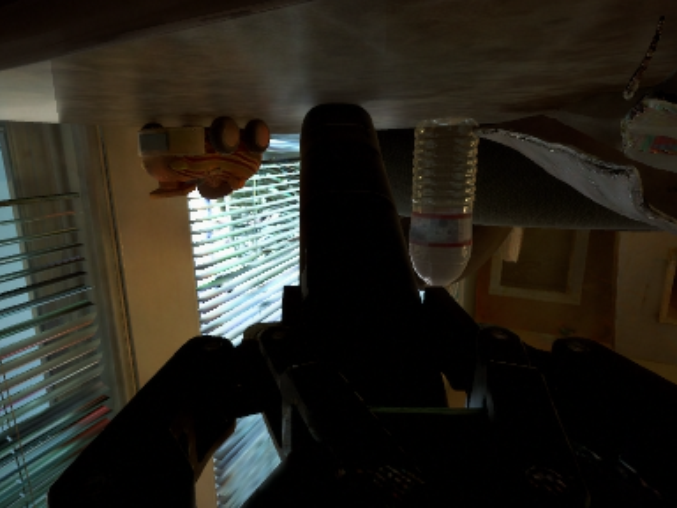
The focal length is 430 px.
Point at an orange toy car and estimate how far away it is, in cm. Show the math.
Pixel: (207, 157)
Edge pixels: (143, 157), (262, 157)
Apparent span = 262 - 143 = 119 px
Actual span ≈ 10.5 cm
Distance from the camera = focal length × actual span / apparent span = 430 × 10.5 / 119 = 37.9 cm
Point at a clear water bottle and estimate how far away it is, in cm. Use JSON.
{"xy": [453, 140], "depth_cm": 41.4}
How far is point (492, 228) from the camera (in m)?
0.746
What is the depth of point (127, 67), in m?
0.155
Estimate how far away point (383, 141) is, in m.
0.635
